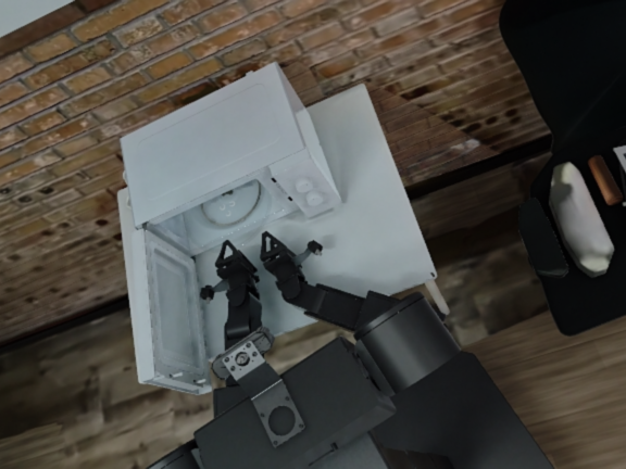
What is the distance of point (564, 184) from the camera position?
1564mm

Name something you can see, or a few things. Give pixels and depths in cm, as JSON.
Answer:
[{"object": "long white block", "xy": [590, 258], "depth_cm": 147.3}, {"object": "brown cylinder", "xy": [613, 199], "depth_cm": 151.9}]

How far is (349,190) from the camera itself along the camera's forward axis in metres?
1.502

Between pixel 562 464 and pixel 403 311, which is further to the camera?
pixel 562 464

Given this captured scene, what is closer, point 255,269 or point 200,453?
point 200,453

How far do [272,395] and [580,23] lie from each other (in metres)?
1.159

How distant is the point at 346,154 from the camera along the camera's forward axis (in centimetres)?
154.5

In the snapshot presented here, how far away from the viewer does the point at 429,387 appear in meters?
1.751

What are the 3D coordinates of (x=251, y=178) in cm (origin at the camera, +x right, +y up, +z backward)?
(-14.0, 12.8, -132.7)

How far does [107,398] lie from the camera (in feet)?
7.851

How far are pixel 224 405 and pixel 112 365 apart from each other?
4.567 feet

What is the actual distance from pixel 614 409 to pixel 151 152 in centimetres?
155.4

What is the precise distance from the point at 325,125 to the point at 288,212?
28.0 cm

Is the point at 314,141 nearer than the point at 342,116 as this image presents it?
Yes

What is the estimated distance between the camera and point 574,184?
1556 millimetres

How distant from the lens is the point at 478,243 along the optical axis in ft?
6.933

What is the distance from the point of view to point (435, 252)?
215.6cm

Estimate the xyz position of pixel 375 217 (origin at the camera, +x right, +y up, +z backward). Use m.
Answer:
(0.156, 0.042, -1.449)
